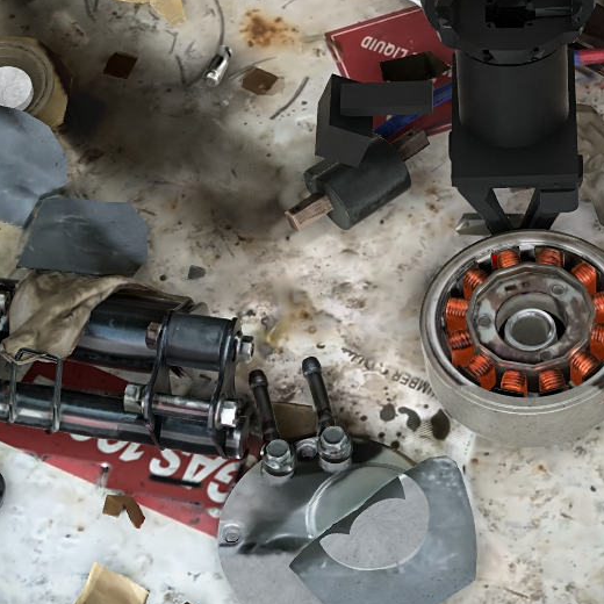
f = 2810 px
### Depth of the black cylindrical component @ (x=367, y=187) from the viewer (centimeters)? Answer in JSON.
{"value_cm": 154}

### 200 cm: is the grey round engine cover @ (x=256, y=524) farther than that from the camera? Answer in JSON.
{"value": false}

### Depth of the grey sheet @ (x=444, y=558) from the viewer (centimeters)? Answer in JSON.
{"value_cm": 143}

### What's the range from the camera to the stator @ (x=507, y=333) (centimeters)? Answer in JSON.
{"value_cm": 147}

### How far from the camera would you say the spot at (x=548, y=58) is (centimeters)? Answer in JSON.
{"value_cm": 142}

### i need the depth for the spot at (x=440, y=498)
Use centimeters. Answer in JSON.
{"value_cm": 145}

### So how far away from us is the spot at (x=602, y=35) in this picture (centimeters)? Answer in JSON.
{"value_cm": 161}

### Based on this photo, what's the distance between the grey sheet @ (x=444, y=558) and the grey round engine cover @ (x=256, y=524) (centimeters)? Answer in JSON.
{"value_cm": 10}

